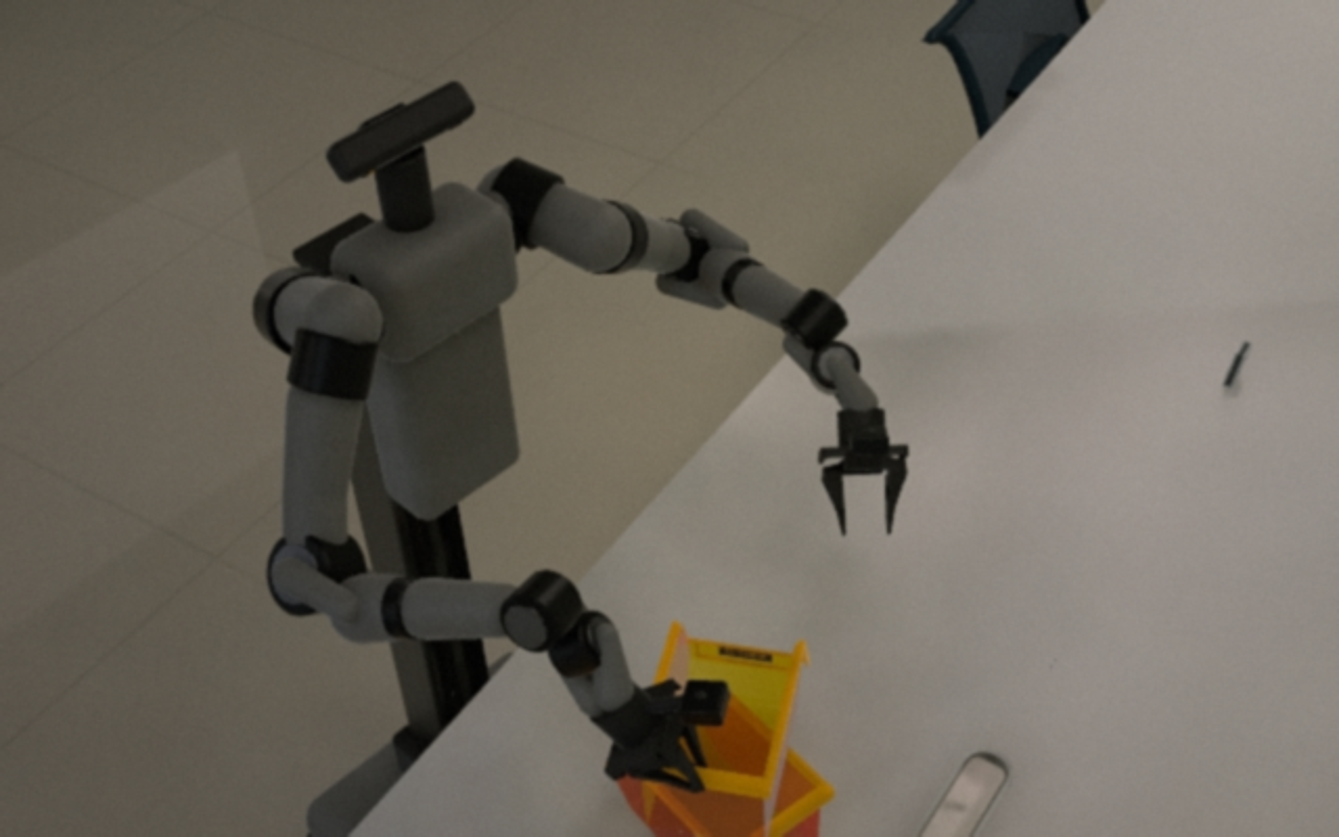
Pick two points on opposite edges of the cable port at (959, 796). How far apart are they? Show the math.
Physical size: about 6.2 cm
Edges: (943, 786), (989, 816)
Size in the image = sqrt((989 - 943)^2 + (816 - 786)^2) = 55 px
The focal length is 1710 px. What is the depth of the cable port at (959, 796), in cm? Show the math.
Distance = focal length * physical size / size in the image = 1710 * 6.2 / 55 = 192.8 cm
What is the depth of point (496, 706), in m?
2.129
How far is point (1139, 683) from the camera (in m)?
2.111
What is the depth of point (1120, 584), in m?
2.231
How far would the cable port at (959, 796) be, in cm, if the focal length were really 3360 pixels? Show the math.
Distance = focal length * physical size / size in the image = 3360 * 6.2 / 55 = 378.8 cm
